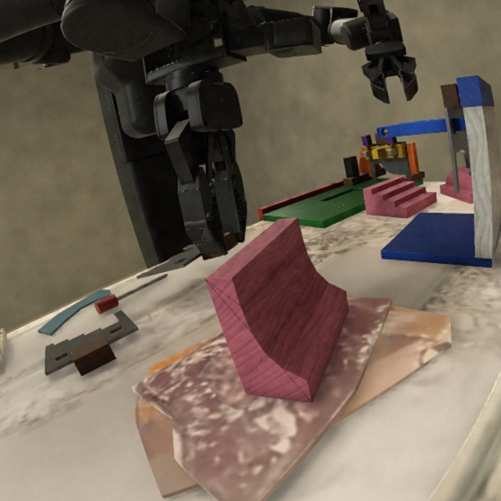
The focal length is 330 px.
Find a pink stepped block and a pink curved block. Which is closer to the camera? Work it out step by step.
Pink stepped block: at (401, 199), depth ~ 43.1 cm
Pink curved block: at (286, 312), depth ~ 18.0 cm
Comparison: 18.0 < 43.1
Closer to the camera: pink curved block
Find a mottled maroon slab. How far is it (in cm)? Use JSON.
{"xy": [246, 443], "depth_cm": 13.8}
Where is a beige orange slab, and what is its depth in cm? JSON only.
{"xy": [408, 344], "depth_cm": 18.3}
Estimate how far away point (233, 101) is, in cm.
30.7
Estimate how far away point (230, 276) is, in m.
0.145
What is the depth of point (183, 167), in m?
0.275
